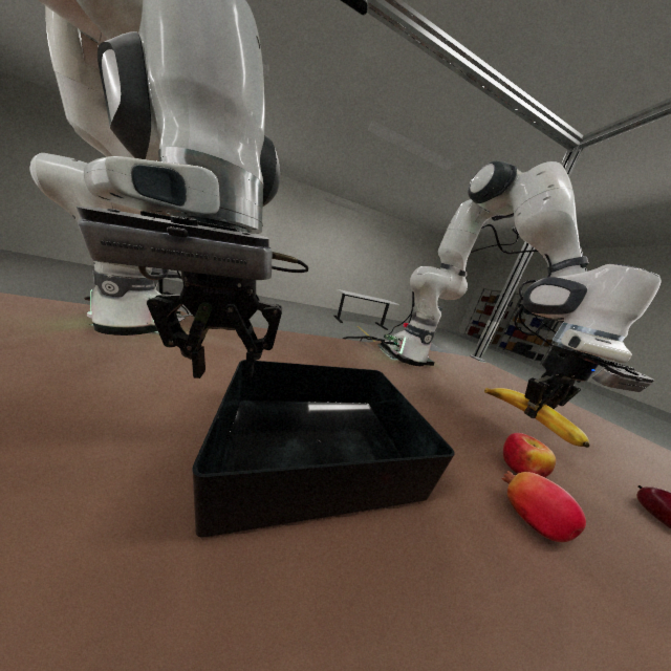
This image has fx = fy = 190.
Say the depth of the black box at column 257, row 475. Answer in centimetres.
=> 19.0 cm
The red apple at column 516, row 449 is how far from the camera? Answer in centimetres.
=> 39.0 cm
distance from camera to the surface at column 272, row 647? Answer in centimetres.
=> 15.8 cm
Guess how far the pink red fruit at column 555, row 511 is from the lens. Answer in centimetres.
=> 26.9 cm
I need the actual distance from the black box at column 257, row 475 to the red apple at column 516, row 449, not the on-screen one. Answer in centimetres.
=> 49.2 cm
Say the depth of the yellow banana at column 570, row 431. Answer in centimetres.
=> 40.3 cm
